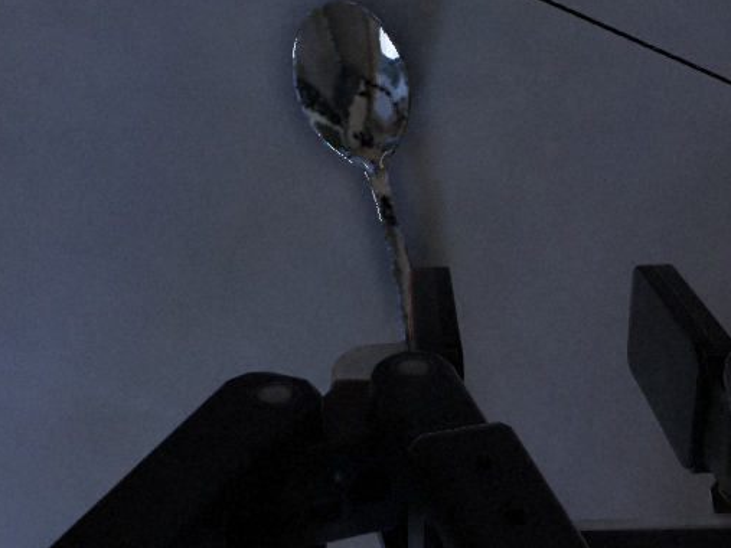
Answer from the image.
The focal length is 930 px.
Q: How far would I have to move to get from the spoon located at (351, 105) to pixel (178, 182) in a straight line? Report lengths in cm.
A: 6.4 cm
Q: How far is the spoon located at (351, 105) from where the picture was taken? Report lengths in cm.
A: 30.6 cm
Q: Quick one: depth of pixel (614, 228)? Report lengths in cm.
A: 31.8 cm
